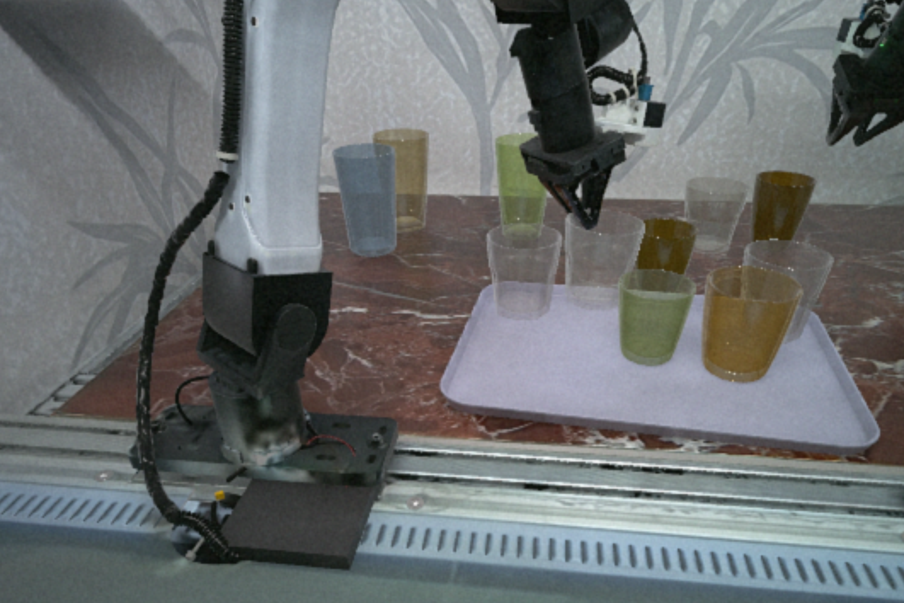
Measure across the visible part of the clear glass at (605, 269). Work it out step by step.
Actual size ≈ 11.4 cm
Endpoints: (605, 209), (605, 310)
Size in pixels = 310 - 209 = 101 px
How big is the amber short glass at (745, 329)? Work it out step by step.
Actual size ≈ 11.4 cm
Endpoints: (735, 381), (758, 267)
Size in pixels = sqrt((758 - 735)^2 + (381 - 267)^2) = 116 px
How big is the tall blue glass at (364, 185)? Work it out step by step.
Actual size ≈ 15.8 cm
Endpoints: (363, 143), (366, 257)
Size in pixels = sqrt((366 - 363)^2 + (257 - 143)^2) = 114 px
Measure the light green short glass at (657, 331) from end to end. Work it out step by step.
Actual size ≈ 10.0 cm
Endpoints: (657, 269), (657, 365)
Size in pixels = 365 - 269 = 96 px
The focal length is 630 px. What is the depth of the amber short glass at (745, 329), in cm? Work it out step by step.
Distance = focal length * actual size / size in pixels = 630 * 11.4 / 116 = 61.9 cm
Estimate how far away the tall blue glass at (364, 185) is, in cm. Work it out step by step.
Distance = focal length * actual size / size in pixels = 630 * 15.8 / 114 = 87.3 cm
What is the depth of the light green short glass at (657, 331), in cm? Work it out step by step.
Distance = focal length * actual size / size in pixels = 630 * 10.0 / 96 = 65.6 cm
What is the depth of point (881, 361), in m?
0.649
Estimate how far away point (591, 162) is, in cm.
61.0
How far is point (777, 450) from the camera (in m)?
0.529
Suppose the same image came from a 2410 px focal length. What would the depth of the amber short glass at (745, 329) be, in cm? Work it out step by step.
Distance = focal length * actual size / size in pixels = 2410 * 11.4 / 116 = 236.8 cm
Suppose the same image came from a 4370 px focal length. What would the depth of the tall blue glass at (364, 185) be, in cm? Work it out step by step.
Distance = focal length * actual size / size in pixels = 4370 * 15.8 / 114 = 605.7 cm
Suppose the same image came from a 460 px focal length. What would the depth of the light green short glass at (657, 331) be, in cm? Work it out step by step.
Distance = focal length * actual size / size in pixels = 460 * 10.0 / 96 = 47.9 cm
